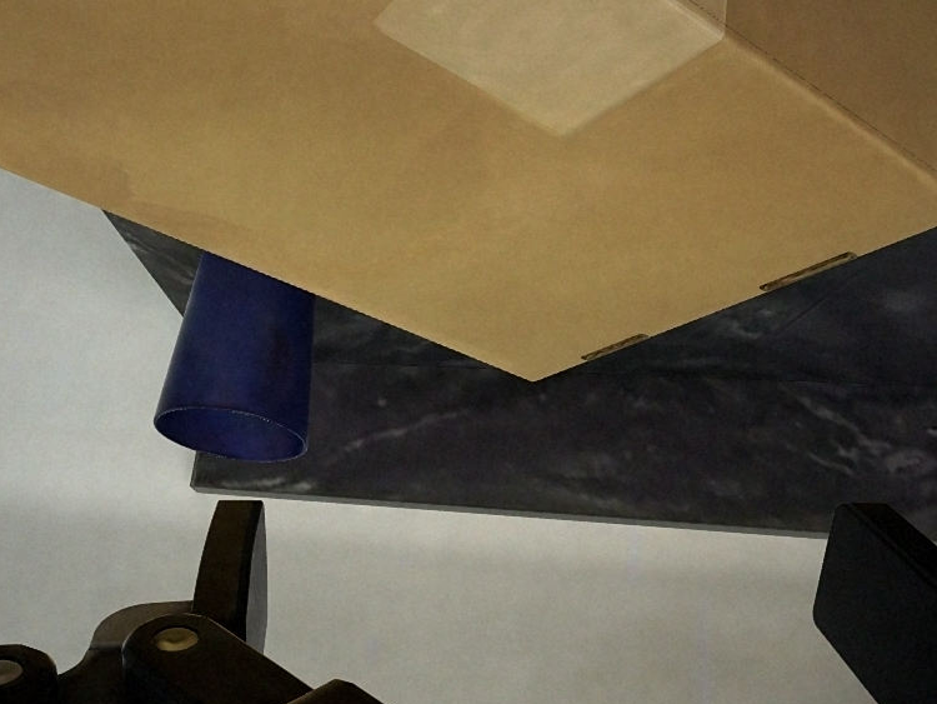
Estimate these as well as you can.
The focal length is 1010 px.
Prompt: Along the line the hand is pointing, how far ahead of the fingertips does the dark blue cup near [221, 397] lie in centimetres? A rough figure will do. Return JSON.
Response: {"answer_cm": 32}

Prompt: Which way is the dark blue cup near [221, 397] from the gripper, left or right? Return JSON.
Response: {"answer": "left"}

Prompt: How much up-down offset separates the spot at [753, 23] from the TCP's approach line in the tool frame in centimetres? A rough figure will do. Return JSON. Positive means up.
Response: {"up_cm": 8}

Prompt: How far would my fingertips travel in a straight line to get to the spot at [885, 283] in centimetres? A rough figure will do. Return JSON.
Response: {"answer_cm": 45}

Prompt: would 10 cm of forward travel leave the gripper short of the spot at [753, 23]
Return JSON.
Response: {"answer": true}

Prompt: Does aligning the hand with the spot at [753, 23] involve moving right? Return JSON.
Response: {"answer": true}

